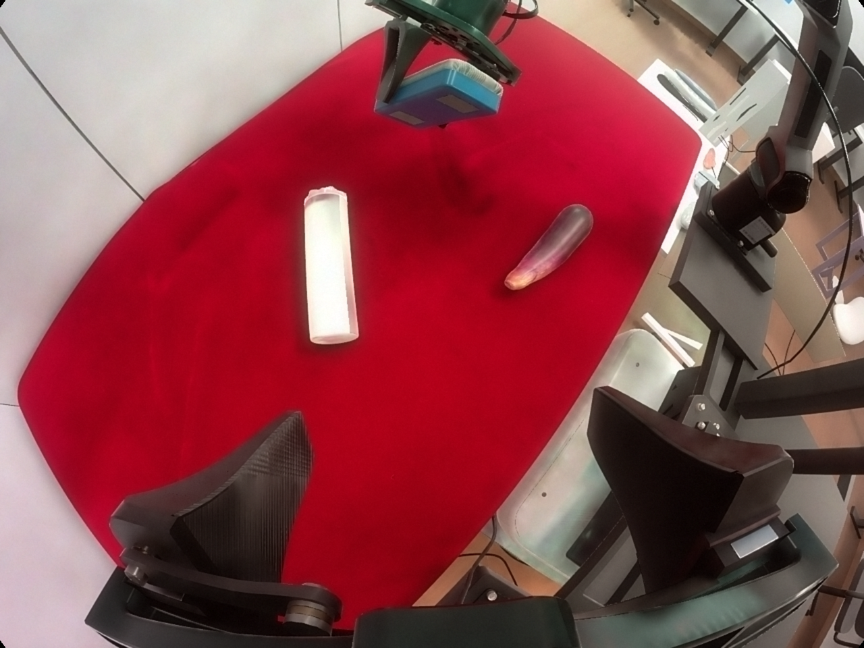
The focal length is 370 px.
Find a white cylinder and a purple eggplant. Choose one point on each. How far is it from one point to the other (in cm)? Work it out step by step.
White cylinder: pixel (323, 300), depth ≈ 33.9 cm
Purple eggplant: pixel (537, 259), depth ≈ 39.1 cm
Offset in the image plane ≈ 22.4 cm
Depth offset = 39.1 − 33.9 = 5.2 cm
Total distance = √(offset in the image plane² + depth offset²) = √(22.4² + 5.2²) = 23.0 cm
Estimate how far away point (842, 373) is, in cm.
21.3
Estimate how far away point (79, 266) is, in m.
0.345
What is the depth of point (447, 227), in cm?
42.6
